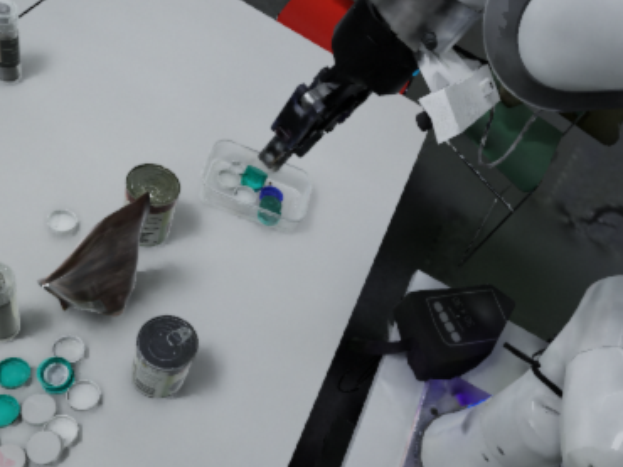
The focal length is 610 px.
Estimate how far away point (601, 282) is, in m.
0.699
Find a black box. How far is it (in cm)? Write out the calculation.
Position in the image: (463, 316)
Opposite edges: (426, 290), (435, 379)
Size in the image = √((435 − 426)² + (379 − 290)²) = 89 px
True size ≈ 14.1 cm
Distance = focal length × true size / size in the image = 610 × 14.1 / 89 = 96.6 cm
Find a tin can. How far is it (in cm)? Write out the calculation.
Position in the image: (170, 359)
Opposite edges: (136, 344), (188, 368)
Size in the image = √((188 − 136)² + (368 − 344)²) = 57 px
True size ≈ 6.9 cm
Distance = focal length × true size / size in the image = 610 × 6.9 / 57 = 73.8 cm
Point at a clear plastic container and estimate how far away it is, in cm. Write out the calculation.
Position in the image: (300, 184)
Opposite edges: (203, 166), (308, 204)
Size in the image = √((308 − 203)² + (204 − 166)²) = 112 px
True size ≈ 18.4 cm
Distance = focal length × true size / size in the image = 610 × 18.4 / 112 = 100.2 cm
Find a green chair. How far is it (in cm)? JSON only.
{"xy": [519, 169], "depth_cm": 183.7}
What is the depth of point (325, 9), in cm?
191.9
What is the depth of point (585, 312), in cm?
67.9
